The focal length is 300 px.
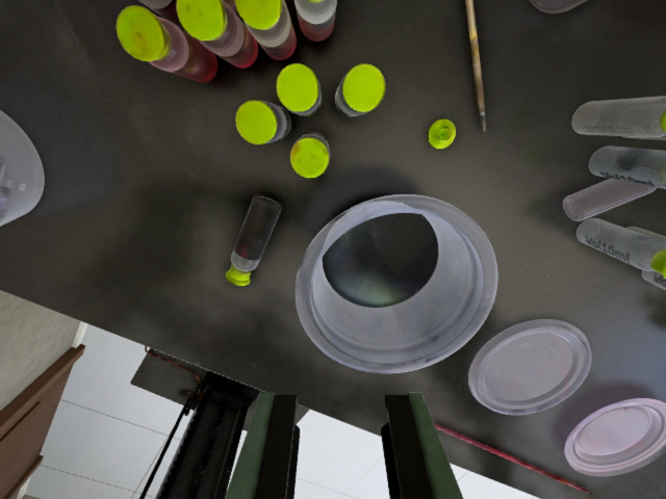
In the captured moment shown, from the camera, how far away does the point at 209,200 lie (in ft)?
0.63

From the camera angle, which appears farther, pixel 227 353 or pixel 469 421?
pixel 469 421

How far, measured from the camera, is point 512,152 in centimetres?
18.8

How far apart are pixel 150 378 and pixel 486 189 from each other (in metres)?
1.08

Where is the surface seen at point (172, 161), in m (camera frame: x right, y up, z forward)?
(-0.096, 0.053, 0.183)

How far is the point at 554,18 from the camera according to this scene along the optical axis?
16.2cm

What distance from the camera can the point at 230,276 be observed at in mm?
199

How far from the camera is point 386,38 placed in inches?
6.40

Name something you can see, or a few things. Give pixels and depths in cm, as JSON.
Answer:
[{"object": "translucent lid", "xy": [502, 374], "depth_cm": 25.8}, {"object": "loose green cap", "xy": [438, 138], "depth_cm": 17.6}]

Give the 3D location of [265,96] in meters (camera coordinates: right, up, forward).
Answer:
(-0.038, 0.086, 0.171)

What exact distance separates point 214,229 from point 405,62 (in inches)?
5.93

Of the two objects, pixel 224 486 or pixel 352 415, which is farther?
pixel 224 486

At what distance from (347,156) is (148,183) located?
12.3 cm

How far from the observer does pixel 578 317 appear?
238 mm

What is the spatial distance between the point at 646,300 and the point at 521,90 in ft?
0.64

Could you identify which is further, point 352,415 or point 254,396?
point 254,396

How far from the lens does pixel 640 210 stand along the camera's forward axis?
8.09 inches

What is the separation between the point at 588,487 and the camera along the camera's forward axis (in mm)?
326
